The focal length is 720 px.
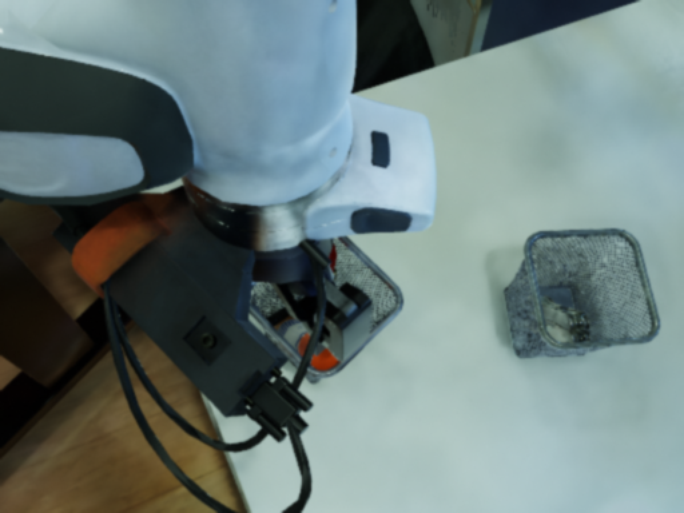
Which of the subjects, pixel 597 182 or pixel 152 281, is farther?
pixel 597 182

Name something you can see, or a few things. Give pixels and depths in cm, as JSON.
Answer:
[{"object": "grey mesh organiser", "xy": [353, 249], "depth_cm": 57.5}]

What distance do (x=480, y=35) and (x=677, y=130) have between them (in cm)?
35.4

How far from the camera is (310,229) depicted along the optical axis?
35.2 centimetres

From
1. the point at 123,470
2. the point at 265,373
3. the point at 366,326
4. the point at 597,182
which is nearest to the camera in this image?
the point at 265,373

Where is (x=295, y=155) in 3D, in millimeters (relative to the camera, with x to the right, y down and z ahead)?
(-19, -42, 303)

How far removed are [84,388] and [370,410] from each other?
868 mm

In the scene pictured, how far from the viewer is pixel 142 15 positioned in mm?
234

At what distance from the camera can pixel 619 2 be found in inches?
42.09

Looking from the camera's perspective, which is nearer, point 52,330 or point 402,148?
point 402,148

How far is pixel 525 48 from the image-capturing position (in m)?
0.801

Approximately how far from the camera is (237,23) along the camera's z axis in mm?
231

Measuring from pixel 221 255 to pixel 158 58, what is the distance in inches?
5.34

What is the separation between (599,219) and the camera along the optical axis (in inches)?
28.79

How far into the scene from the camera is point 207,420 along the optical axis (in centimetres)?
133.9

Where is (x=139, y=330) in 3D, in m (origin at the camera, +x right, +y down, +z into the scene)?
(-0.390, 0.143, 1.387)

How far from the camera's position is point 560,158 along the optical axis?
2.471ft

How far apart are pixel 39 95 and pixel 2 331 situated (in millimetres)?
764
